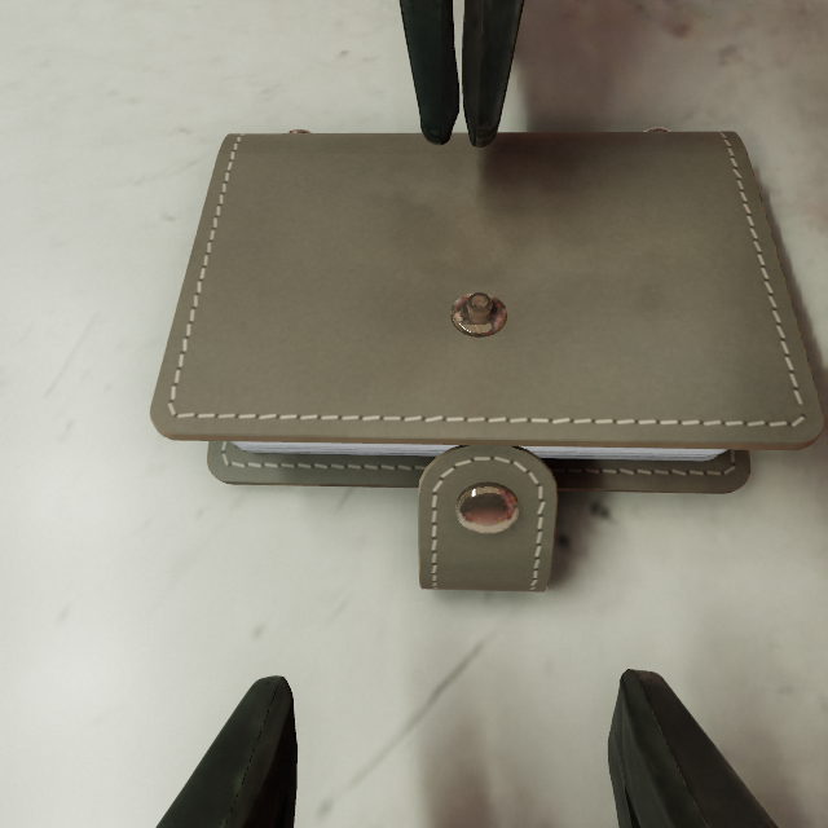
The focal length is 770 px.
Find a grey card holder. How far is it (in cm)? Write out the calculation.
Pixel: (522, 261)
Endpoints: (161, 362), (807, 358)
Size in pixels = √((807 − 161)² + (362 − 358)²) = 646 px
Real size ≈ 10.4 cm
Distance = focal length × real size ÷ size in pixels = 770 × 10.4 ÷ 646 = 12.4 cm
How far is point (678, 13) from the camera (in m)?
0.182
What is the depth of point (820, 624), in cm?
14.1
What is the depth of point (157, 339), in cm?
16.3
